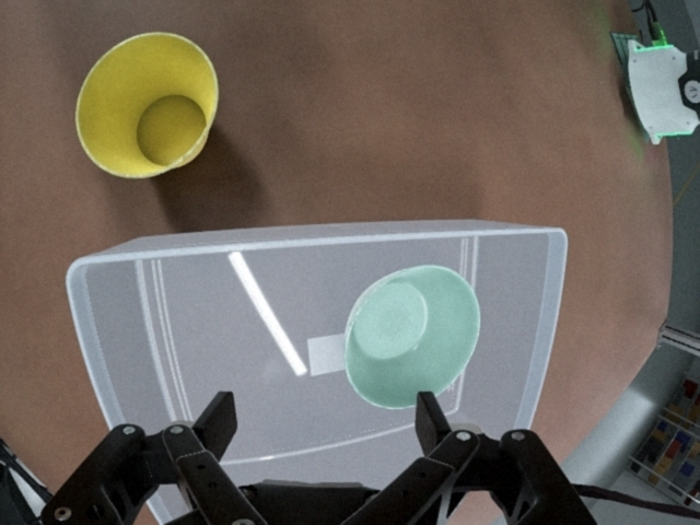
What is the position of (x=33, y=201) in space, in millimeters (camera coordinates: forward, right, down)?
(174, -247, -47)

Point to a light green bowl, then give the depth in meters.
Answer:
(404,326), 0.294 meters

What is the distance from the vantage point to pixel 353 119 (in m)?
0.250

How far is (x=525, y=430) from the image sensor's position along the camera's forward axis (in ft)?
0.313

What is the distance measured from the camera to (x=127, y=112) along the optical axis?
16.9 cm

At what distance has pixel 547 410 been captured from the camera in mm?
440

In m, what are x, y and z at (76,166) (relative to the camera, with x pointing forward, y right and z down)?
(0.184, -0.205, -0.072)

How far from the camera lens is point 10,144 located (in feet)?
0.510

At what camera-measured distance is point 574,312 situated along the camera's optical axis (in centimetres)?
40.7

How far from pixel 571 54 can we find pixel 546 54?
6.7cm

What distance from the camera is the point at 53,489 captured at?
8.13 inches

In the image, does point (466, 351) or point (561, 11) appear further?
point (561, 11)

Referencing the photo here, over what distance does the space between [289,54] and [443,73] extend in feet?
0.465

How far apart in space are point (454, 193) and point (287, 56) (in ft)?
0.618

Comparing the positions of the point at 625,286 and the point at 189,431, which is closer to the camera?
the point at 189,431

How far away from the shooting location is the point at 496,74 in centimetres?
28.7

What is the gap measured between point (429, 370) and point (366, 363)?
5.7 centimetres

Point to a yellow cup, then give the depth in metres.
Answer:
(143, 111), 0.190 metres

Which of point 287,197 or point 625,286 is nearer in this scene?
point 287,197
